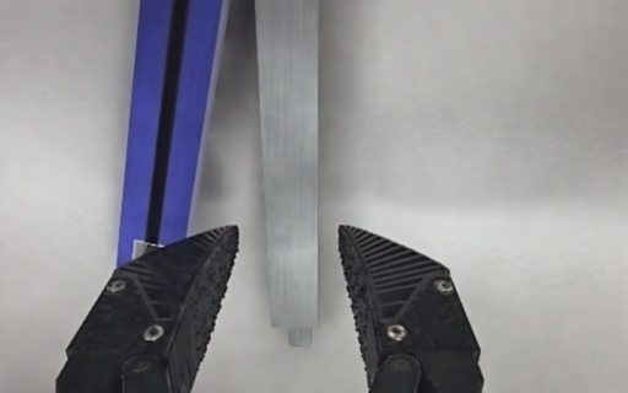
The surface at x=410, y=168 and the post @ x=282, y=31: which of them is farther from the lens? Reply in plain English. When the surface at x=410, y=168 and the post @ x=282, y=31 are compared by camera distance, the farther is the surface at x=410, y=168.
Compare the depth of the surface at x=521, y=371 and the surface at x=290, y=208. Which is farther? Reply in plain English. Comparing the surface at x=290, y=208 and the surface at x=521, y=371, the more distant object is the surface at x=521, y=371.
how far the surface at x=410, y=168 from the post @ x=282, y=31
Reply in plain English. A string stretched from the surface at x=410, y=168 to the post @ x=282, y=31 would measure 3.0 inches.
